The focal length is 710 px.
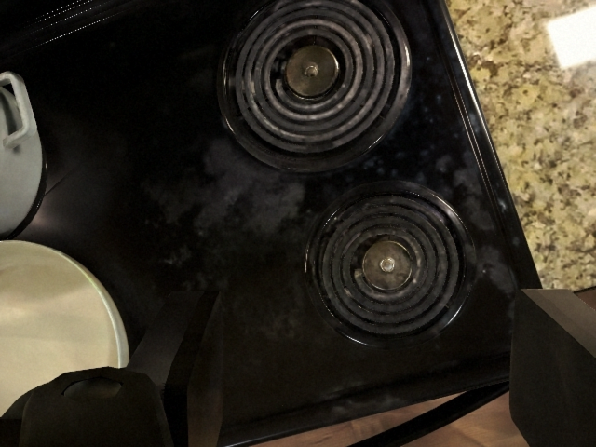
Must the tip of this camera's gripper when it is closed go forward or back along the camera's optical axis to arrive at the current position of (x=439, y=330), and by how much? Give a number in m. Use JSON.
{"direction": "forward", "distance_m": 0.636}

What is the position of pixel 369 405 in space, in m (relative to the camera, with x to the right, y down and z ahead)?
(0.075, 0.193, 0.751)

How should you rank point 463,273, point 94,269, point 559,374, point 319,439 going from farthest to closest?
point 319,439
point 94,269
point 463,273
point 559,374

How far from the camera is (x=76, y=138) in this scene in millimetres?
881

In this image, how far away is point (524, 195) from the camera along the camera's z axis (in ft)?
2.631

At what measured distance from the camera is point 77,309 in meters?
0.833

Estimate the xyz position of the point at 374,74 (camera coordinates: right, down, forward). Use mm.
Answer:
(89, -174, 825)

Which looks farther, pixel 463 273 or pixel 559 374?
pixel 463 273

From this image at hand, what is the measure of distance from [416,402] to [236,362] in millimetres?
205

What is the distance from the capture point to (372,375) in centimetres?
76.2

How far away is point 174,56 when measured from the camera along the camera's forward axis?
2.828 feet

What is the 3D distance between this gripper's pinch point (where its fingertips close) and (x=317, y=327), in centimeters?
67.8

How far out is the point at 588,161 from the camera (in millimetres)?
790

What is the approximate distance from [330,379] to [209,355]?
2.290 ft

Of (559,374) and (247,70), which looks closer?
(559,374)

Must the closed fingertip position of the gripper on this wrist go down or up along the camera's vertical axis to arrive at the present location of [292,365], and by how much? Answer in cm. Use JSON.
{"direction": "down", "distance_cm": 13.8}

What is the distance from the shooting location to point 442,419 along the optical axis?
2.619ft

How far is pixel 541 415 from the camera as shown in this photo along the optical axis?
0.317 feet

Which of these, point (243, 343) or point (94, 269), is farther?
point (94, 269)

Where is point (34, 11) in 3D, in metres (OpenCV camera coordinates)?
(-0.327, -0.263, 0.881)

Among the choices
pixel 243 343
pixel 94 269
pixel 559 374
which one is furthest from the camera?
pixel 94 269

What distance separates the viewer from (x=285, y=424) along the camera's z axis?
770 millimetres

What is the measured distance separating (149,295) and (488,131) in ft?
1.401

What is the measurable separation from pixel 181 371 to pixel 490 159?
714mm

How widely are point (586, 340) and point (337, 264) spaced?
2.260ft

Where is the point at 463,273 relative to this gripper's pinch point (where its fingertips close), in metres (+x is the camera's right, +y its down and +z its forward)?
(0.164, 0.034, 0.638)

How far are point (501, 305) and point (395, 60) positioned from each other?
11.63 inches
